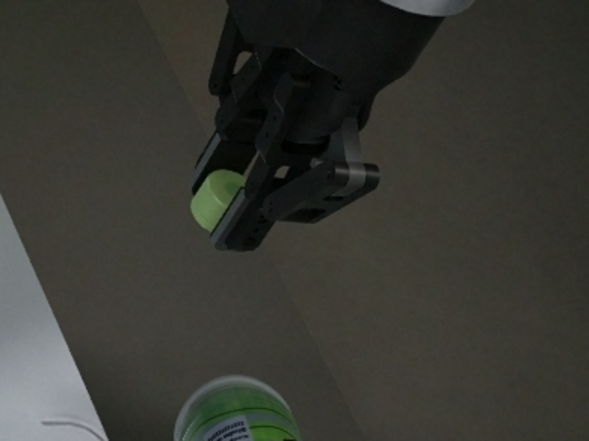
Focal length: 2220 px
Looking through the camera, the spot at pixel (434, 20) is about 0.96 m away.
Measured from the camera, the closer of the spot at pixel (278, 206) and the spot at pixel (393, 329) is the spot at pixel (278, 206).
The range from the camera to the spot at pixel (443, 239) is 3.03 m.
The camera is separated from the spot at pixel (366, 177) by 0.98 m.
